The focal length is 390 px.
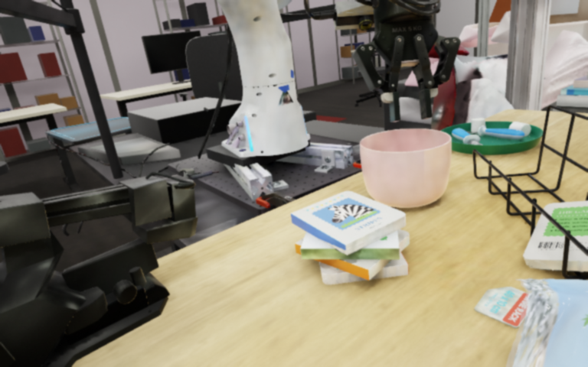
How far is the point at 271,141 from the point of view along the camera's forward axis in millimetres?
786

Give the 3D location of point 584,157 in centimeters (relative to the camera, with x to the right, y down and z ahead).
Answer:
(48.2, -4.4, 64.0)

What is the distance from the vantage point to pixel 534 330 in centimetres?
24.2

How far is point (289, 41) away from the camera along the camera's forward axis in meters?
0.761

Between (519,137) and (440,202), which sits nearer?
(440,202)

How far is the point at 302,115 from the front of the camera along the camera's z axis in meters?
0.845

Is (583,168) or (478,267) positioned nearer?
(478,267)

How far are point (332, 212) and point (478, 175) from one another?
1.045 feet

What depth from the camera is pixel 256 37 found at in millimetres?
718

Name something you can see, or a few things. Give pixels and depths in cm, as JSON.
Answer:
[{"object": "black wire holder", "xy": [565, 260], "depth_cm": 35.3}, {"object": "white board book", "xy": [313, 245], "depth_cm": 40.3}, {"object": "pink container", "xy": [402, 178], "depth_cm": 50.8}]

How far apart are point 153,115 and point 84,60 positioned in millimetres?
491

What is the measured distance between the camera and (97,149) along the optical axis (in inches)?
48.73

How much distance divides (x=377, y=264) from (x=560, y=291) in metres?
0.163

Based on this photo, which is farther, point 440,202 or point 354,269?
point 440,202

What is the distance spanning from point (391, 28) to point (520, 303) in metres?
0.351

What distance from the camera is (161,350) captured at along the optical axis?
0.342 metres

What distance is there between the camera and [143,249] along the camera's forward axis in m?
0.409

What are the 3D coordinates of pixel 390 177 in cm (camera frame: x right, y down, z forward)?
(12.8, -0.9, 51.5)
